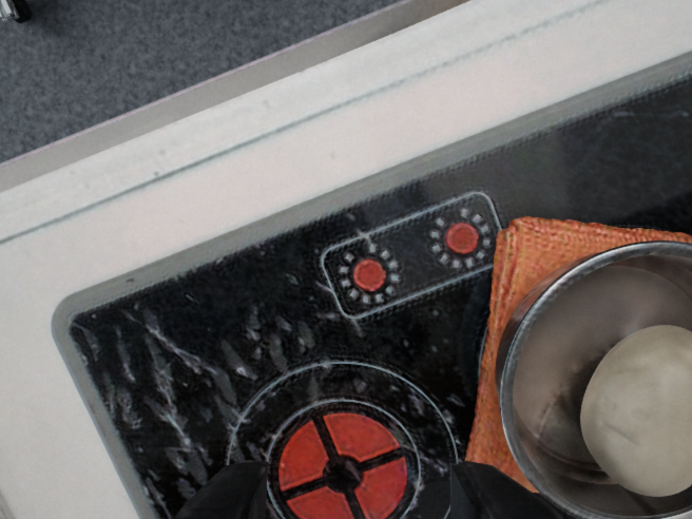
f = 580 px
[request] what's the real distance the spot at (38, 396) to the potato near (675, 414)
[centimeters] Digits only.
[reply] 23
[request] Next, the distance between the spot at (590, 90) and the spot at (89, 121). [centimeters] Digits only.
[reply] 78
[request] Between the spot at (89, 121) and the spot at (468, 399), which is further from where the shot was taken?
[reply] spot at (89, 121)
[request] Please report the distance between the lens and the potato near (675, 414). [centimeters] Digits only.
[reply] 18
